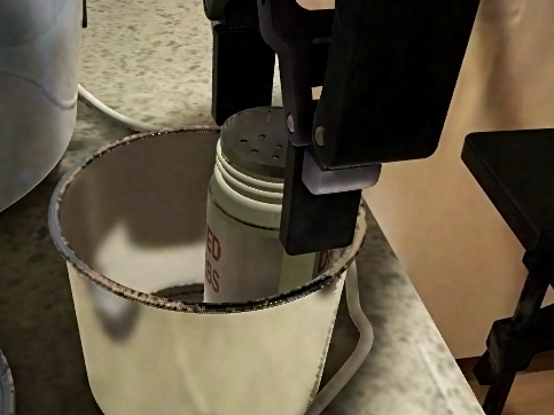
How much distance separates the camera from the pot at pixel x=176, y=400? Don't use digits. two hundred thirty-one millimetres
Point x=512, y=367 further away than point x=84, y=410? yes
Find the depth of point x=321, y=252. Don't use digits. two hundred forty millimetres
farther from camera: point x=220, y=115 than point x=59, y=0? no
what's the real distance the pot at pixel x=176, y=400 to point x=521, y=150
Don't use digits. four hundred twelve millimetres
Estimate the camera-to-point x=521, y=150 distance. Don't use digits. five hundred sixty-one millimetres
